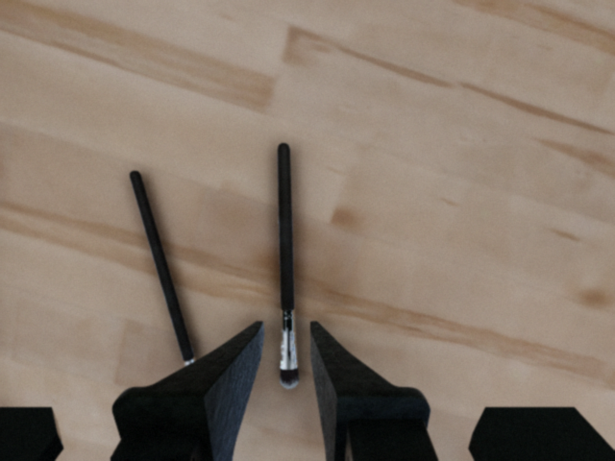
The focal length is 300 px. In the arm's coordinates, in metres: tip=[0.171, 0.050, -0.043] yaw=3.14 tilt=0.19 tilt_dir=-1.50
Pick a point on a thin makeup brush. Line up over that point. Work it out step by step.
Thin makeup brush: pixel (159, 260)
Going straight down, the gripper lands at: (288, 320)
Gap right in the picture ≈ -0.068 m
Gap up in the picture ≈ 0.037 m
Picture right, in the arm's axes = (cos(yaw), sin(yaw)) = (cos(3.14), sin(3.14)) = (-1.000, 0.002)
Picture up, in the arm's axes = (-sin(yaw), cos(yaw)) = (-0.002, -1.000)
Move = gap right · picture right + gap up · picture up = -0.068 · (-1.000, 0.002) + 0.037 · (-0.002, -1.000) = (0.068, -0.037) m
Target = tip + move = (0.171, 0.050) + (0.068, -0.037) = (0.239, 0.013) m
Distance to move = √(0.068² + (-0.037)²) = 0.077 m
Lined up before moving (within 0.02 m)? 0.077 ≥ 0.02, so no
